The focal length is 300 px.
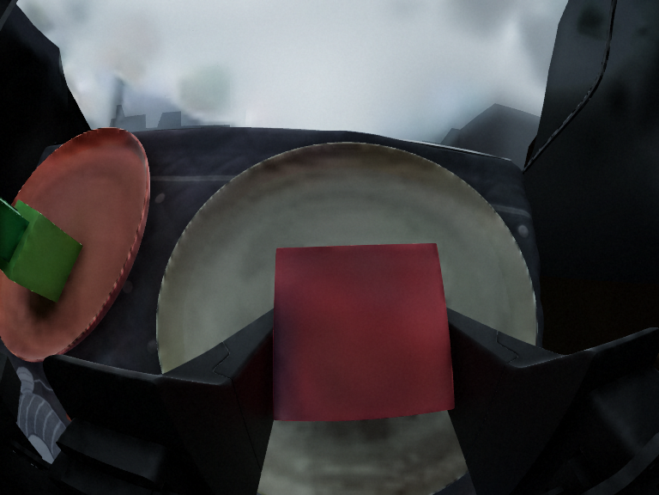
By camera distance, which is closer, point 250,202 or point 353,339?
point 353,339

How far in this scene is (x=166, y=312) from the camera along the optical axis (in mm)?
139

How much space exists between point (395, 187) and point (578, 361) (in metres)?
0.158

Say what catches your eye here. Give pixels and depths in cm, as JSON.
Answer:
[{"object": "red cube", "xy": [396, 346], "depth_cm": 7.7}, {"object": "green cube", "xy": [48, 251], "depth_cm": 14.5}]

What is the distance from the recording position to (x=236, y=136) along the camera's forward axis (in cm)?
21.0

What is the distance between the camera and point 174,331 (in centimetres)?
14.0

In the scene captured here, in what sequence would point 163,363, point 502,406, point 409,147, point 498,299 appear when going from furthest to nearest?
1. point 409,147
2. point 498,299
3. point 163,363
4. point 502,406

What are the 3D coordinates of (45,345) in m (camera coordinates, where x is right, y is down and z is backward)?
(-0.203, 0.070, -0.139)

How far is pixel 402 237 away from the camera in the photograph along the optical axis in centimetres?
17.4

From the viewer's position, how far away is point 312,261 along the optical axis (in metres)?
0.088

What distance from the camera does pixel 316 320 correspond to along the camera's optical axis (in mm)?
81

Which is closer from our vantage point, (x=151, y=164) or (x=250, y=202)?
(x=250, y=202)

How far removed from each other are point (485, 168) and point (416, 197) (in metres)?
0.067

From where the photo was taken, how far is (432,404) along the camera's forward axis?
0.070 meters

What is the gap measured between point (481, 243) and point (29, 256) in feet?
0.952

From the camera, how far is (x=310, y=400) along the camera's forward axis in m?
0.072

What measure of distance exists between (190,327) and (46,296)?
5.08 inches

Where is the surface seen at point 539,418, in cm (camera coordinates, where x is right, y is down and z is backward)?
(4.0, 3.3, -4.1)
